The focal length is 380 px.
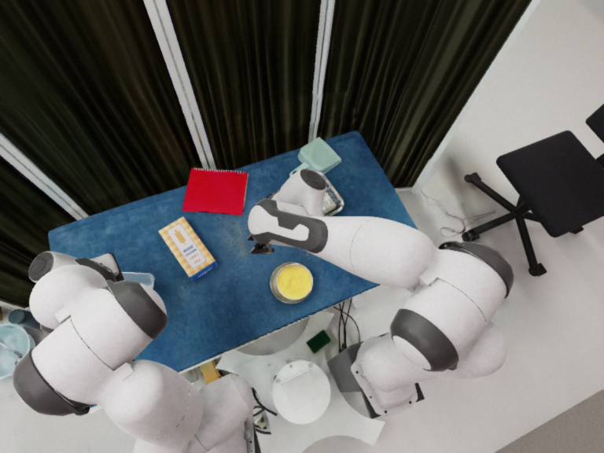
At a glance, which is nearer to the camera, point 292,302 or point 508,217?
point 292,302

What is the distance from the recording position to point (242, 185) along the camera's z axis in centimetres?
141.0

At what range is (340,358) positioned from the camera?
141.4 cm

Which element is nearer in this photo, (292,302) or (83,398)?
(83,398)

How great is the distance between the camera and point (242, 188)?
140.5 cm

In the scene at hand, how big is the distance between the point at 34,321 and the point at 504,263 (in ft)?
6.387

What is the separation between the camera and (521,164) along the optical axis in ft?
5.953

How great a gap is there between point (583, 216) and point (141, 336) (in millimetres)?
1912

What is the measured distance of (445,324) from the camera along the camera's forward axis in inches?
20.51

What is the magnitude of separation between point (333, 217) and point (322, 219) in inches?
0.76

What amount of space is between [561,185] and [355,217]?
1590 millimetres

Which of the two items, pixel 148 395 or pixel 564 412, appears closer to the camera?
pixel 148 395

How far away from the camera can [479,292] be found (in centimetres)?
53.7

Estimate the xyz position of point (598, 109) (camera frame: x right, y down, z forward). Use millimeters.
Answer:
(1389, -546, 1772)

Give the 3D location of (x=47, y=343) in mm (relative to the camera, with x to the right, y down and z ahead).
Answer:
(-356, 163, 530)

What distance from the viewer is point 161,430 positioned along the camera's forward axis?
1.905ft

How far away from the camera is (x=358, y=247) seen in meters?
0.614
